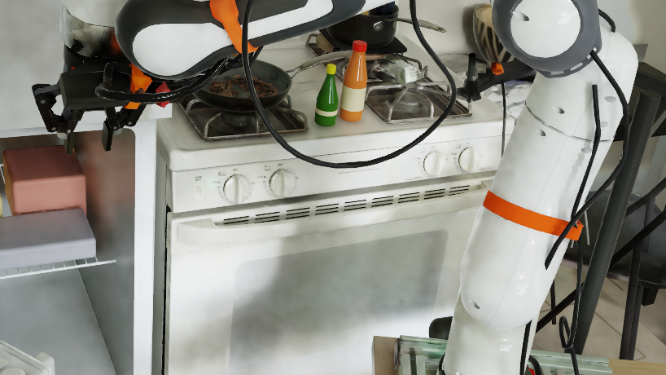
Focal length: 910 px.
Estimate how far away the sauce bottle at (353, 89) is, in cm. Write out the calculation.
Real span ~ 16.7 cm
Opposite edges: (349, 121), (360, 40)
Span in pixels = sqrt((360 - 349)**2 + (121 - 40)**2) = 82 px
Distance = focal length * real span / span in pixels = 910 * 16.7 / 82 = 185.3 cm
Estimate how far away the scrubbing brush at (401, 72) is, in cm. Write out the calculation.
Real span ~ 10.2 cm
Opposite edges: (376, 64), (419, 79)
Span in pixels = sqrt((419 - 376)**2 + (79 - 64)**2) = 46 px
Distance = focal length * real span / span in pixels = 910 * 10.2 / 46 = 201.8 cm
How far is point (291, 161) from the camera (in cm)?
173.4
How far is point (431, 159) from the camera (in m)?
1.885
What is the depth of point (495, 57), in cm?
263.2
